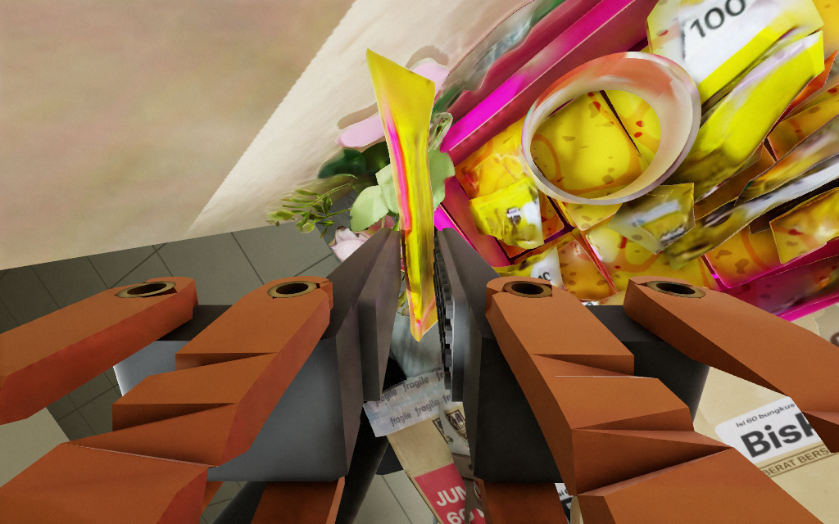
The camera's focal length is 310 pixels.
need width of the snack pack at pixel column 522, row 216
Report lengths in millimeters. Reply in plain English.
The width across the snack pack at pixel column 522, row 216 works out to 53 millimeters.
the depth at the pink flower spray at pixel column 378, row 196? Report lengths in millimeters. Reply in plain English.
From the viewpoint of this photo, the pink flower spray at pixel column 378, row 196 is 188 millimeters away.
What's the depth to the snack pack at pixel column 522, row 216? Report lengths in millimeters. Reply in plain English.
The depth of the snack pack at pixel column 522, row 216 is 232 millimeters.
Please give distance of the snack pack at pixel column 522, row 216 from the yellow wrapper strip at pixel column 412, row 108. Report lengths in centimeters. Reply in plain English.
The actual distance between the snack pack at pixel column 522, row 216 and the yellow wrapper strip at pixel column 412, row 108 is close to 16.2 centimeters.
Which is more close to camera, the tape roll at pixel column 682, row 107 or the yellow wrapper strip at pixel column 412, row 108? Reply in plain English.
Looking at the tape roll at pixel column 682, row 107 and the yellow wrapper strip at pixel column 412, row 108, the camera sits closer to the yellow wrapper strip.
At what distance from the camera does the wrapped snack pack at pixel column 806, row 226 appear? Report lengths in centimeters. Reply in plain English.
From the viewpoint of this photo, the wrapped snack pack at pixel column 806, row 226 is 17.8 centimeters away.
